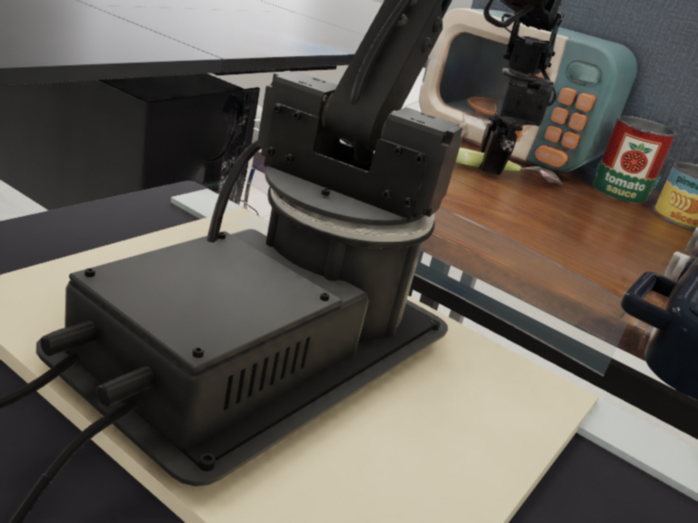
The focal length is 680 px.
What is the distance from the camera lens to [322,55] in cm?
93.0

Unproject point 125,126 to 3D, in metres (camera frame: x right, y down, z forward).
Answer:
(-0.292, -0.177, 0.893)

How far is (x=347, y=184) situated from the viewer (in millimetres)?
364

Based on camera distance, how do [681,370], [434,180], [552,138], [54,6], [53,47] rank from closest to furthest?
[434,180] → [681,370] → [53,47] → [552,138] → [54,6]

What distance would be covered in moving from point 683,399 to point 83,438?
0.791 metres

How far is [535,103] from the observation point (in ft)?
2.394

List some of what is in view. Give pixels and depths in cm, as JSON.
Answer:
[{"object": "utensil", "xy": [515, 167], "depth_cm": 76.9}, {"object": "tomato sauce can", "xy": [628, 169], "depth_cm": 76.8}]

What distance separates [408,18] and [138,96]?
1.955 feet

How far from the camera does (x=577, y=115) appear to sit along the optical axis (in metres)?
0.782

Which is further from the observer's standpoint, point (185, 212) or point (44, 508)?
point (185, 212)

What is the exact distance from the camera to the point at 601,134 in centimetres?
81.2

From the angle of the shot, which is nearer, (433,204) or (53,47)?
(433,204)

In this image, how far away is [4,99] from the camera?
1044 millimetres

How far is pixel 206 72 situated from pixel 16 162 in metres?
0.468

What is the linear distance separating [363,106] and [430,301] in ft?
4.636

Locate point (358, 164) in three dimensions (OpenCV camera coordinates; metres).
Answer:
(0.005, -0.055, 0.390)

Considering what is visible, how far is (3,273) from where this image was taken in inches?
16.33

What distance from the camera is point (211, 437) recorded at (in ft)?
0.958
